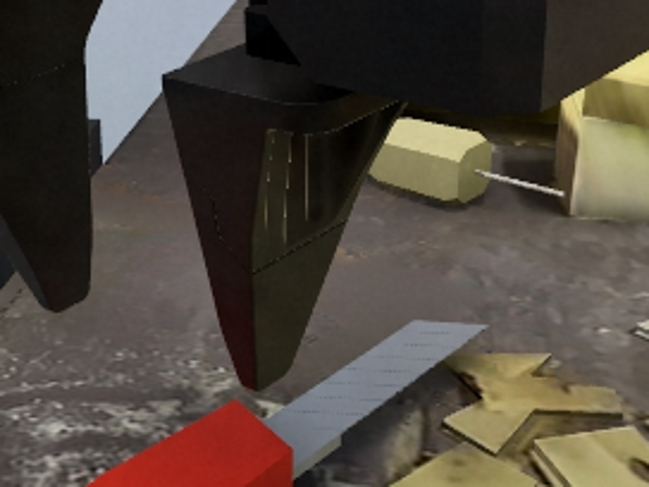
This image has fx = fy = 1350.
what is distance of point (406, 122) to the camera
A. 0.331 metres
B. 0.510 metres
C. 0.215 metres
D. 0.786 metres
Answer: B. 0.510 metres
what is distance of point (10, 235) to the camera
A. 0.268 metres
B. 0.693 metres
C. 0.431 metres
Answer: A. 0.268 metres
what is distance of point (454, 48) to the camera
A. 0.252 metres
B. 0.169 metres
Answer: B. 0.169 metres
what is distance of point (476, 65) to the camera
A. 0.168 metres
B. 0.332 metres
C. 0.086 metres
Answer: A. 0.168 metres
